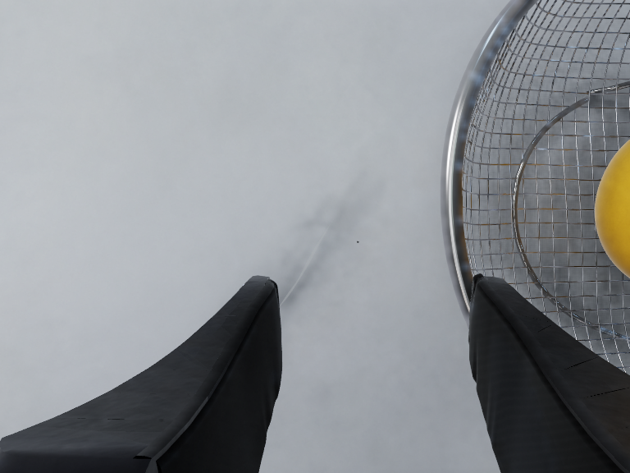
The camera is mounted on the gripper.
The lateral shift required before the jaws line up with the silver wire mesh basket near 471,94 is 0.030 m right.
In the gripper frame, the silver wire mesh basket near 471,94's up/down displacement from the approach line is 0.036 m up.
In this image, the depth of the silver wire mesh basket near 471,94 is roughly 0.167 m.
